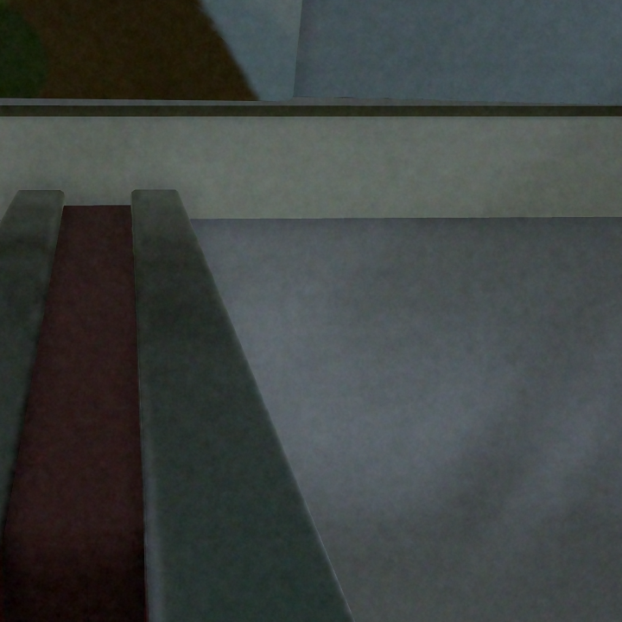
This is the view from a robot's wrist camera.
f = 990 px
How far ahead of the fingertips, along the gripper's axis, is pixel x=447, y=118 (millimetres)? 9
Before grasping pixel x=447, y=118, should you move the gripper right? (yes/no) Yes
